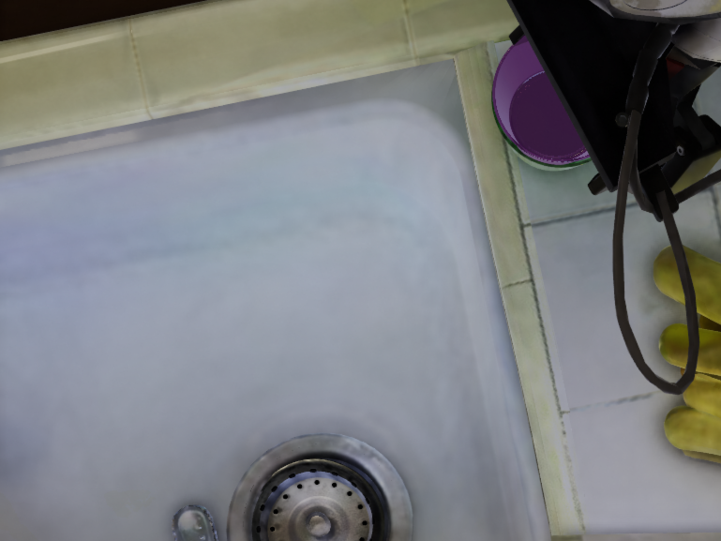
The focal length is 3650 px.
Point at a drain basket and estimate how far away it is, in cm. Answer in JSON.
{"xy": [328, 527], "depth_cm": 226.6}
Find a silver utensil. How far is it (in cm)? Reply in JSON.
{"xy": [196, 521], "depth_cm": 225.7}
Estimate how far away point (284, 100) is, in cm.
212.7
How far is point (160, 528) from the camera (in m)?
2.260
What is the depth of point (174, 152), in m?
2.130
